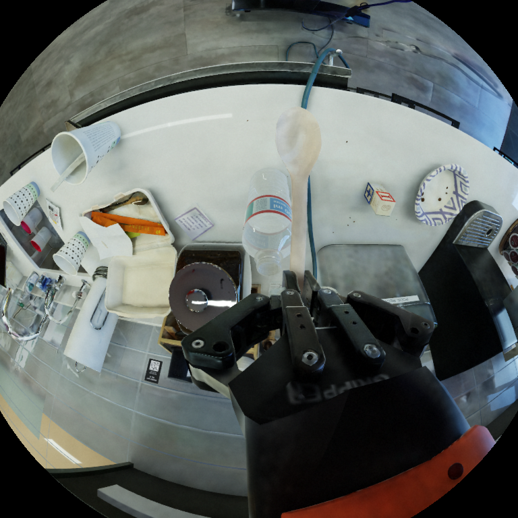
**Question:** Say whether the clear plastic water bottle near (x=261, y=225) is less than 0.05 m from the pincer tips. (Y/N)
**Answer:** N

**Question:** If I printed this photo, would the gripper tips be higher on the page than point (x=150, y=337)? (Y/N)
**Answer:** Y

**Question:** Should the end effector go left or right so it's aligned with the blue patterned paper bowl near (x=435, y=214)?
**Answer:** Right

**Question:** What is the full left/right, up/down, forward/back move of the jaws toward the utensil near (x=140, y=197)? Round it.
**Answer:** 0.26 m to the left, 0.08 m up, 0.23 m forward

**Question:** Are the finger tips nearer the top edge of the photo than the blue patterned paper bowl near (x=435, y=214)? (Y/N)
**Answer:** N

